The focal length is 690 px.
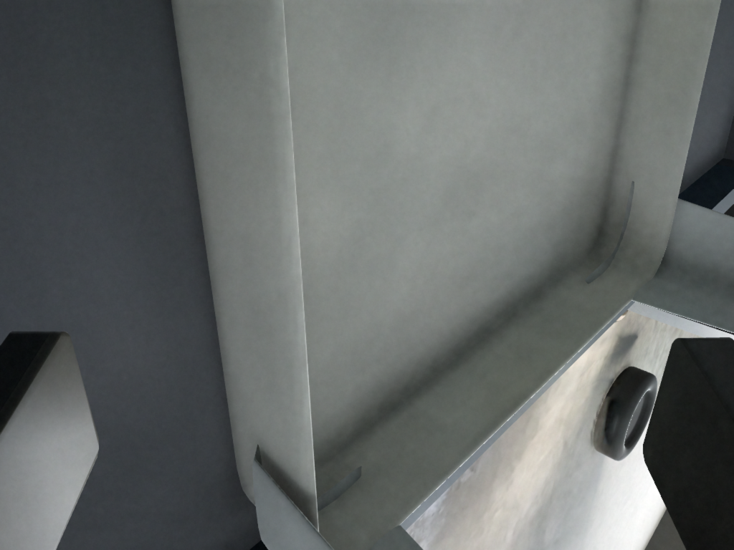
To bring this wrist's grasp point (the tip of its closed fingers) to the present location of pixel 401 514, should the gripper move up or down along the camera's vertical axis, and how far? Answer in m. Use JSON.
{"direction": "down", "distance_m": 0.090}

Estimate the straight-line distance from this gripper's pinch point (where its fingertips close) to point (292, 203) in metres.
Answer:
0.087

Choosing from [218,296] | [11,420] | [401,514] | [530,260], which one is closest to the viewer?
[11,420]

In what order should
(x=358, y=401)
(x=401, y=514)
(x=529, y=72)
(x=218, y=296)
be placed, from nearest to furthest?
(x=218, y=296) < (x=401, y=514) < (x=358, y=401) < (x=529, y=72)

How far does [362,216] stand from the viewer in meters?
0.276

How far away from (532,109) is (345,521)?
0.221m

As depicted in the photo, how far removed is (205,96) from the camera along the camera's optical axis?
0.621 ft

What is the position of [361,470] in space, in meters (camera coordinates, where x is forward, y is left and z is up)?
(0.308, 0.002, -0.087)

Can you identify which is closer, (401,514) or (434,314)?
(401,514)

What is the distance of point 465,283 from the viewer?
0.360m

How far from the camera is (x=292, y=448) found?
22.6cm

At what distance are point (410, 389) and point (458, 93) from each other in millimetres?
147

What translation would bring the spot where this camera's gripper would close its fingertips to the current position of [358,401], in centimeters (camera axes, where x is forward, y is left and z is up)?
(21.7, 0.4, -4.7)

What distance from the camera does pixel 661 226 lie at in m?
0.461

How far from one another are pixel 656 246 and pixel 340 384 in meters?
0.273

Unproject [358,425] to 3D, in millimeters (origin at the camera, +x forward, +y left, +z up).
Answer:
(324, 4, -70)

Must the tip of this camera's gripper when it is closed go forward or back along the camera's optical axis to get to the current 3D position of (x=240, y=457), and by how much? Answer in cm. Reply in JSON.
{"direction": "forward", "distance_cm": 16.1}

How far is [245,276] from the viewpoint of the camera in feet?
0.684

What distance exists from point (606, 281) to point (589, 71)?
13.9 centimetres

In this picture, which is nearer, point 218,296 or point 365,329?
point 218,296

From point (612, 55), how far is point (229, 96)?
305mm

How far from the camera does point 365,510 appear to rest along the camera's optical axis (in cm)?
29.0

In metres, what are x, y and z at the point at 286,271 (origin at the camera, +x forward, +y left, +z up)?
(0.191, 0.022, 0.001)

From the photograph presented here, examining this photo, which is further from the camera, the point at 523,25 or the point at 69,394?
the point at 523,25

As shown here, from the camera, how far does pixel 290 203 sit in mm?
179

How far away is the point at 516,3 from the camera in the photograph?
313 millimetres
